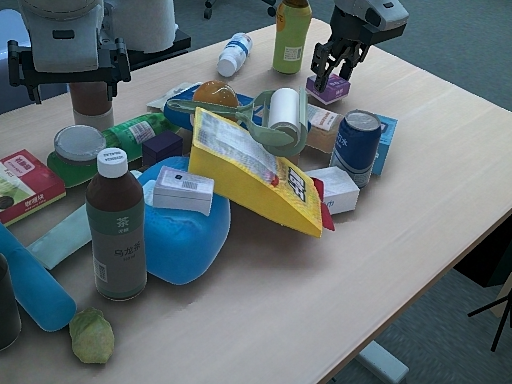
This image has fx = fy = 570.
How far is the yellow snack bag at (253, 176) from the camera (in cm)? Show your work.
Real size ≈ 22.8 cm
Edge pixels: (193, 136), (334, 230)
Size in the image = √((334 - 193)² + (230 - 136)²) = 169 px
Distance = focal length × real size / size in the image = 570 × 22.8 / 169 = 76.9 cm
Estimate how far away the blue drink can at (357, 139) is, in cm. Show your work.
Real size ≈ 10.2 cm
Edge pixels: (348, 174), (365, 111)
Size in the image = √((365 - 348)² + (174 - 111)²) = 65 px
Distance = focal length × real size / size in the image = 570 × 10.2 / 65 = 89.4 cm
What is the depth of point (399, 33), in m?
0.986
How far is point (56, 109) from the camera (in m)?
1.010
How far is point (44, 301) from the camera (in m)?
0.642
